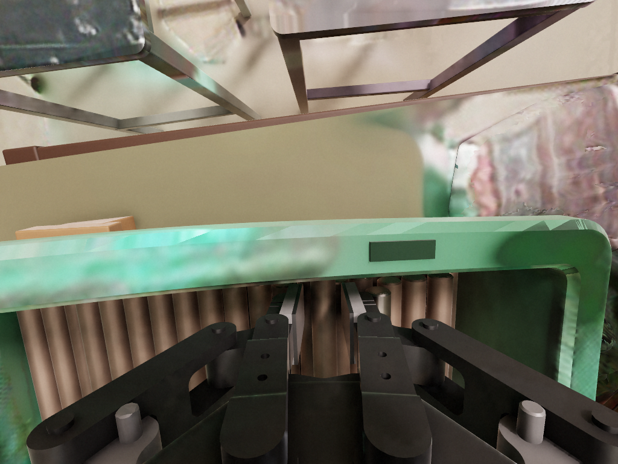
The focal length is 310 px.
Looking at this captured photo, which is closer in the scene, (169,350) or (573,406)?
(573,406)

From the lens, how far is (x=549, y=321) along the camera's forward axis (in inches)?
4.90

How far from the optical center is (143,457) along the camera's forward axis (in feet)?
0.237

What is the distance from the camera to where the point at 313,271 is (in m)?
0.091

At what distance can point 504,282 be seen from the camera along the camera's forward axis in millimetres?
150

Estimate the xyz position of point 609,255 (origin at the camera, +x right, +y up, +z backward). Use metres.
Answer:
(0.108, -0.009, -0.113)

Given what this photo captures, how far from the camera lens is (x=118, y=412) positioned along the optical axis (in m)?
0.074

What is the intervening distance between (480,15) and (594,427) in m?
0.352

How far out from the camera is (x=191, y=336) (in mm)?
107

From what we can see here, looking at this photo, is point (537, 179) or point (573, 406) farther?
point (537, 179)

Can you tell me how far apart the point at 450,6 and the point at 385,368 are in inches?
13.54

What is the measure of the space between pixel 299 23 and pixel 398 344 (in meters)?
0.315

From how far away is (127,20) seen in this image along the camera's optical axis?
0.299 meters

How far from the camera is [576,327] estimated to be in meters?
0.116

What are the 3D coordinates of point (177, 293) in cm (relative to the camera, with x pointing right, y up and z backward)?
(-6.8, -3.2, -16.1)

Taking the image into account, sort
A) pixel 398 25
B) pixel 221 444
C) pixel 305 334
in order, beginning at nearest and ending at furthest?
1. pixel 221 444
2. pixel 305 334
3. pixel 398 25

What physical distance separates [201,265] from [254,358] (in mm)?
29
